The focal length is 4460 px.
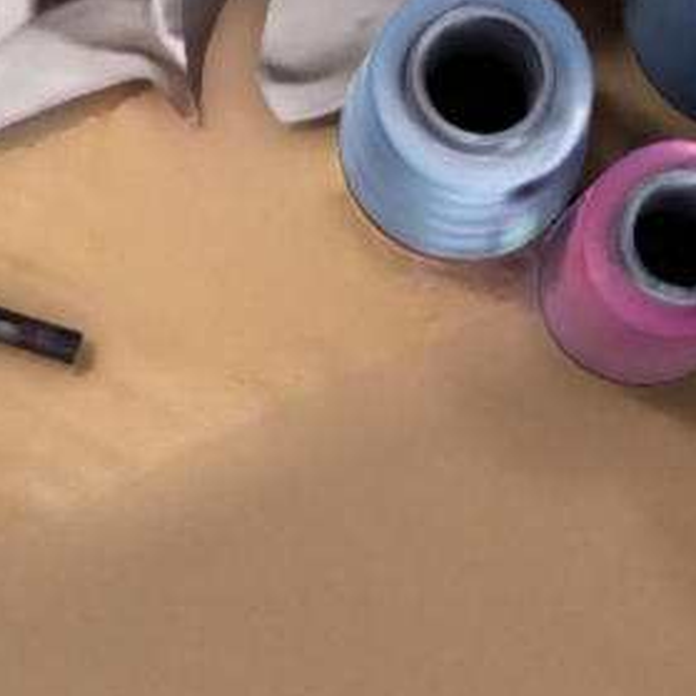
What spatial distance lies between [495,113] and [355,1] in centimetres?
6.5

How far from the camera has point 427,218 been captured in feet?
3.28

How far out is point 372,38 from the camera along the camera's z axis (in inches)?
41.38

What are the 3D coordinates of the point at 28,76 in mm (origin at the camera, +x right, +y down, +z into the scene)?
(-75, -64, 1047)

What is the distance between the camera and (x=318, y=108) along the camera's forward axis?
1.05 m

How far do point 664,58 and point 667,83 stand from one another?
15mm

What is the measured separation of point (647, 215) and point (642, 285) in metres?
0.06

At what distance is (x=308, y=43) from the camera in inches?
41.39

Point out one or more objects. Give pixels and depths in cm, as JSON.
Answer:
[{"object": "light blue thread cone", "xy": [442, 183], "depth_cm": 95.1}]

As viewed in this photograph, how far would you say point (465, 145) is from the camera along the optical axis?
3.090ft

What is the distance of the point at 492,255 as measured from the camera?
1050 mm

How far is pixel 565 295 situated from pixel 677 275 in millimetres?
26

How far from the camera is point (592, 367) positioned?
3.427 feet

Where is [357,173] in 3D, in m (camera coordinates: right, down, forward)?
(0.002, -0.040, 1.025)

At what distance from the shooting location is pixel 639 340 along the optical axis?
0.96m
